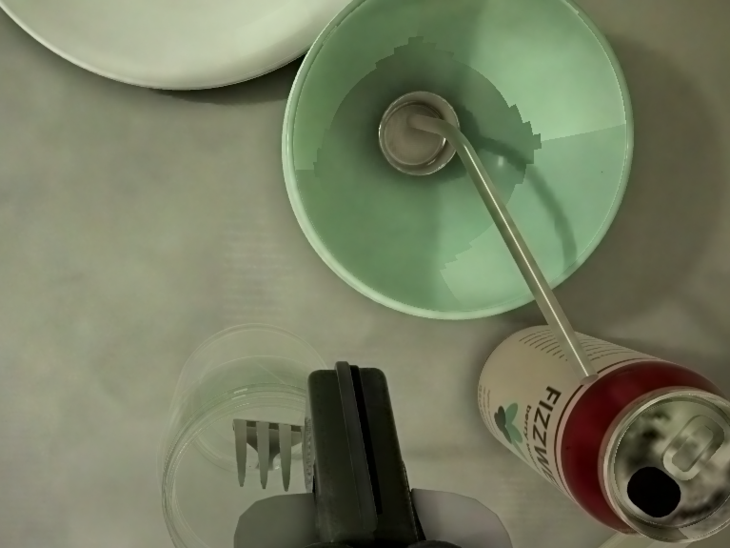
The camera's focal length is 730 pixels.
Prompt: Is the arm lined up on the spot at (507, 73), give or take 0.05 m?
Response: no

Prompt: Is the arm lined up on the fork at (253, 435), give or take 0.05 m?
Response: no

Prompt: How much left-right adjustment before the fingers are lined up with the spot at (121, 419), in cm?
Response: left: 8.5 cm

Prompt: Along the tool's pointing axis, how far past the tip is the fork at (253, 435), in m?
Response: around 0.071 m

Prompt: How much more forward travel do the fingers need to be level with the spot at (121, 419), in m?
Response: around 0.177 m

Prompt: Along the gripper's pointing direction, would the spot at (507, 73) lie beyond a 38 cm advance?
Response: no

